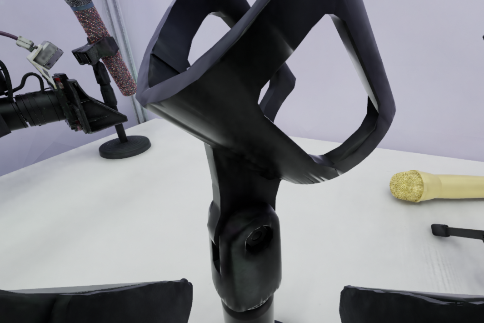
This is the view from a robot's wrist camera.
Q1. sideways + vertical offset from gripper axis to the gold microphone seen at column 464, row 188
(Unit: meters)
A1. 0.296 m to the right / 0.069 m down.

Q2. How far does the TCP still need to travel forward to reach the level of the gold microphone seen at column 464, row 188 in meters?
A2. 0.253 m.

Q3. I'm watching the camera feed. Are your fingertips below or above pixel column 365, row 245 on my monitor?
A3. Below.

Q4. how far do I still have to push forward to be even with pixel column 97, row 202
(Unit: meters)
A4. 0.282 m.

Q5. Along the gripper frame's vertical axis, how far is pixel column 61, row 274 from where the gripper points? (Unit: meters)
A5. 0.131 m down.

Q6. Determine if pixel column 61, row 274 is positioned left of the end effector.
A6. Yes.

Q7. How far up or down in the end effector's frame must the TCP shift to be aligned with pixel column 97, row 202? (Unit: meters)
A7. 0.106 m down.

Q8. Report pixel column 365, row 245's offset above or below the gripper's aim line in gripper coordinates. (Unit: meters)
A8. 0.117 m down.

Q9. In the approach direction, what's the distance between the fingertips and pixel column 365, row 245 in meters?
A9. 0.182 m.

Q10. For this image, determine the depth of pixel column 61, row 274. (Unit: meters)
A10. 0.274 m.

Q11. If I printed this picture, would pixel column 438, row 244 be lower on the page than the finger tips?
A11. No.

